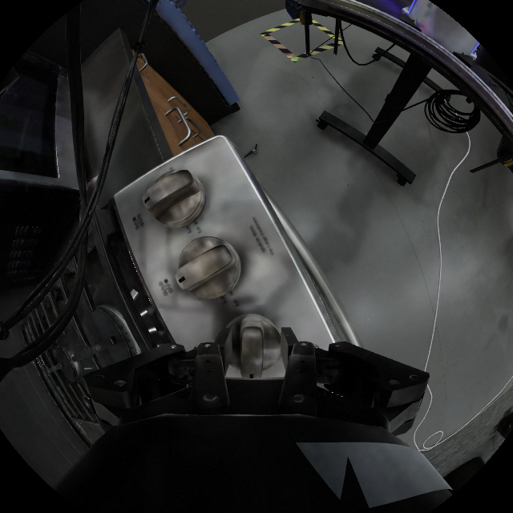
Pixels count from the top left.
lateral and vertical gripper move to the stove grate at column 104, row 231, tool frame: 14.8 cm left; 8.9 cm up
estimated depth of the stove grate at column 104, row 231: 17.0 cm
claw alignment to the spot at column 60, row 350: 39.1 cm left; 12.0 cm down
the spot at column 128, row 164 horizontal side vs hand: left
